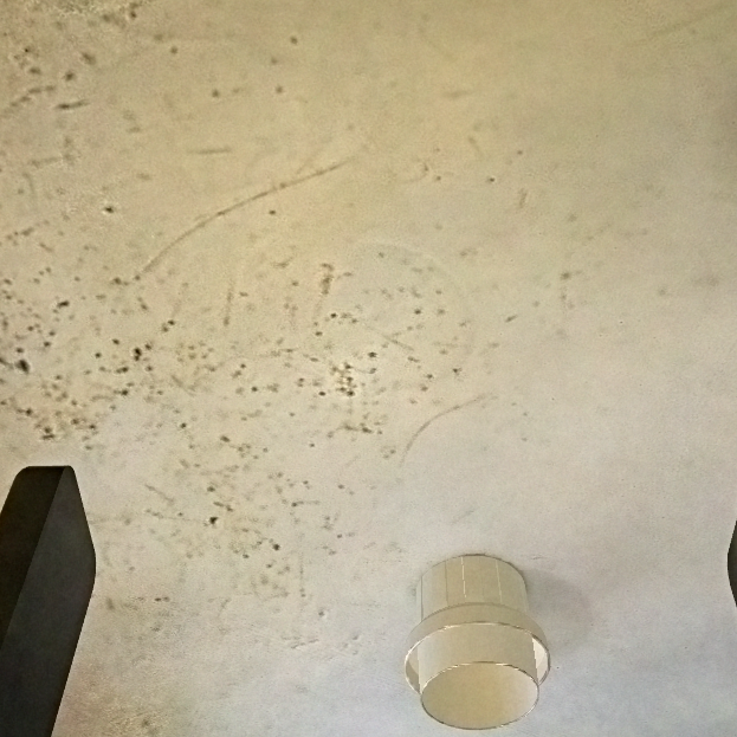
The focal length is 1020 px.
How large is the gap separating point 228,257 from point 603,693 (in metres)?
0.359

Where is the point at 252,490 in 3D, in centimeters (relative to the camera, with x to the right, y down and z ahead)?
(-5.6, 5.9, 49.8)

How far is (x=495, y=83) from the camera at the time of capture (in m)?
0.365

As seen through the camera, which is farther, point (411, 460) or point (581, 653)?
point (581, 653)

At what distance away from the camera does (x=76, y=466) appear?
1.601 ft

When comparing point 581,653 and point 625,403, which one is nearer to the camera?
point 625,403

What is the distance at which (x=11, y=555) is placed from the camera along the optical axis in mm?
116

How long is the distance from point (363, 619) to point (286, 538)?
0.248 feet

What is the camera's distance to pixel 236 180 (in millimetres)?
391

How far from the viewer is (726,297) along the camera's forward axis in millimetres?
421

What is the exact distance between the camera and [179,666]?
586 millimetres

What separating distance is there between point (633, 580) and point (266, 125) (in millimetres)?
312

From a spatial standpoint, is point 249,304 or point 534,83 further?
point 249,304

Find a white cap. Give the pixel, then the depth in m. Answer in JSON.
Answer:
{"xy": [497, 672], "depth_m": 0.534}

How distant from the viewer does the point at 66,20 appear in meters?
0.352

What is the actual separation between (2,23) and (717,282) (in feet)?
0.948

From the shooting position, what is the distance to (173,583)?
542 mm

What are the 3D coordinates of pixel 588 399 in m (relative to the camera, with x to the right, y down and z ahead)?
(0.099, 0.014, 0.459)
